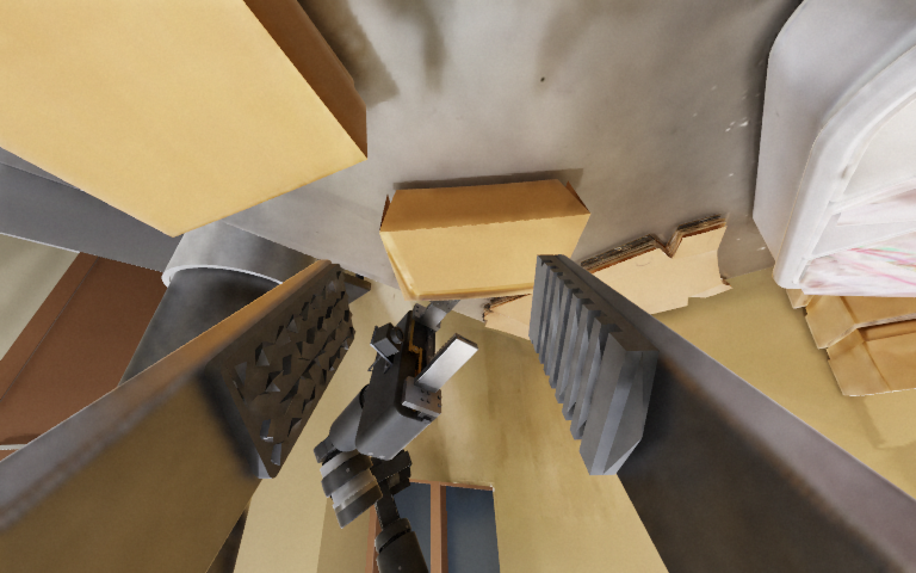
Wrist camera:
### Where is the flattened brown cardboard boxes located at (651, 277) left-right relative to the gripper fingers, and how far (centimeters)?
It's 25 cm to the right.

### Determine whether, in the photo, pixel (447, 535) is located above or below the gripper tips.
Pixel (447, 535) appears below the gripper tips in the photo.

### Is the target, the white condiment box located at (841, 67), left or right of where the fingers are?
It's right for the white condiment box located at (841, 67).

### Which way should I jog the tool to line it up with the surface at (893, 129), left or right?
It's right for the surface at (893, 129).

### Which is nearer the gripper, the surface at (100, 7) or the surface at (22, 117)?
Closer one's the surface at (100, 7).

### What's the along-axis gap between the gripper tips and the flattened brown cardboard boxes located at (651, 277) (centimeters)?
About 24 cm along the axis.

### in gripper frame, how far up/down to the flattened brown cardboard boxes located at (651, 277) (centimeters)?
The up/down move of the end effector in its own frame that lines it up with the flattened brown cardboard boxes located at (651, 277) is 9 cm down.

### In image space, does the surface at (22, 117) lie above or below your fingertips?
The surface at (22, 117) appears above the fingertips in the image.

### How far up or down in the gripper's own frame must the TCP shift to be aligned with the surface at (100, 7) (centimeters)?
The TCP, moving up or down in the tool frame to center on the surface at (100, 7), needs to go 7 cm up.

